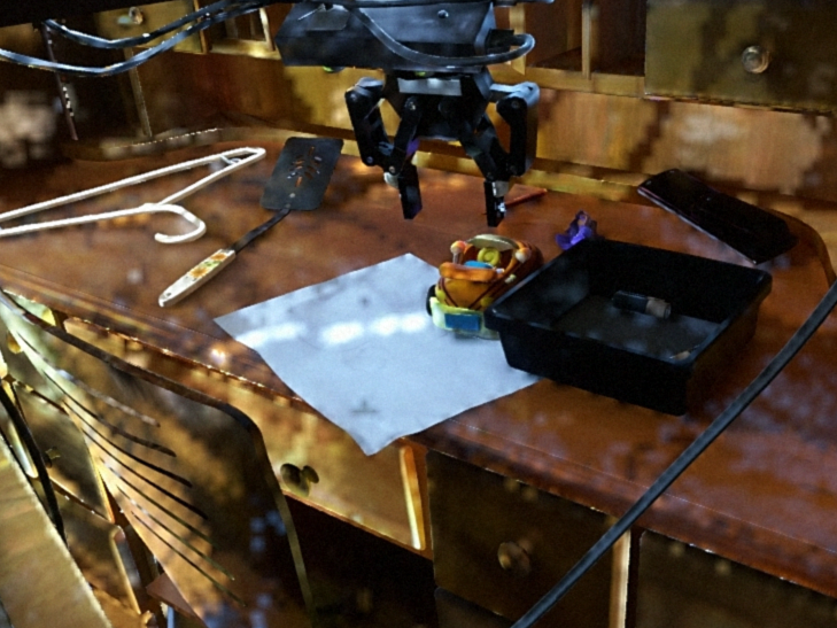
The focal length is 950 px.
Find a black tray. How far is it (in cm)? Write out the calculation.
Pixel: (598, 351)
Edge pixels: (513, 287), (743, 350)
Size in the image = sqrt((743 - 513)**2 + (350 - 287)**2) = 238 px
Actual size ~ 18.5 cm
Depth = focal length * actual size / size in the image = 950 * 18.5 / 238 = 73.8 cm
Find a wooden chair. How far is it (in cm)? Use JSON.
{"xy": [171, 475], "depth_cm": 82.5}
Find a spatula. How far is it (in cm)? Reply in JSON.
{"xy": [285, 192], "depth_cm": 111.2}
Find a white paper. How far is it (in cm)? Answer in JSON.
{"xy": [395, 363], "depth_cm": 77.5}
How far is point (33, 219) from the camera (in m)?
1.143
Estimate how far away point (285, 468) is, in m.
0.825
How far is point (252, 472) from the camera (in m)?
0.721
